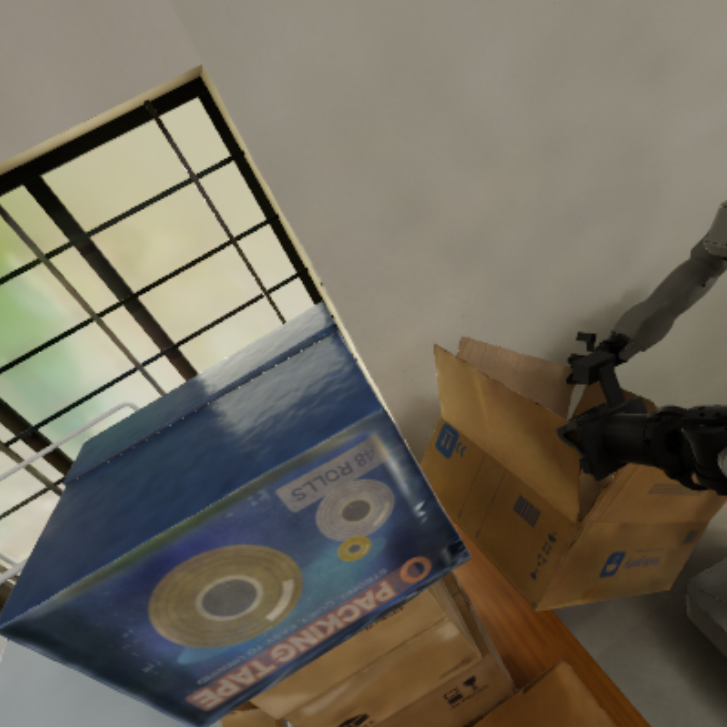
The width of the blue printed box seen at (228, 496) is 40.1 centimetres.
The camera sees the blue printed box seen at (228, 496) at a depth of 38.9 centimetres.
